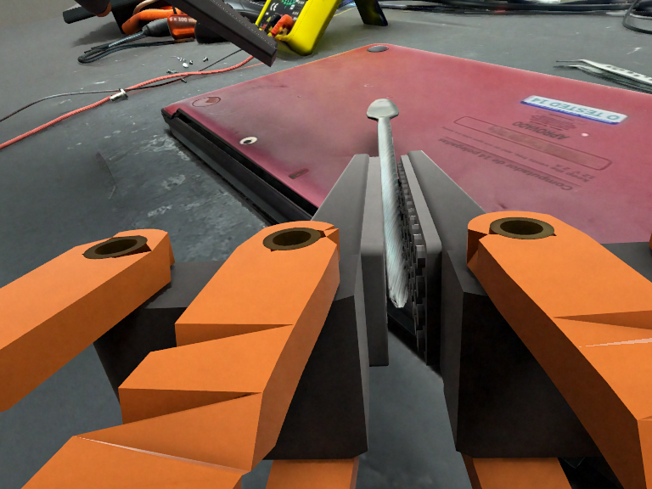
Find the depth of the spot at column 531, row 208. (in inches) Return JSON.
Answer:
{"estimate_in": 5.4}
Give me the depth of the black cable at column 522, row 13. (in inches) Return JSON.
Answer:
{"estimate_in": 17.0}
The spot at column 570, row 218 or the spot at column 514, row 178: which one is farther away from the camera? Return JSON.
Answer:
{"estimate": "spot at column 514, row 178"}
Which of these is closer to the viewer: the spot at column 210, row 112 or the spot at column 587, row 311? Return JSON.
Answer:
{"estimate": "spot at column 587, row 311"}
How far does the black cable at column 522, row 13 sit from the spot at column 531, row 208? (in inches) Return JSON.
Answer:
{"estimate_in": 16.8}
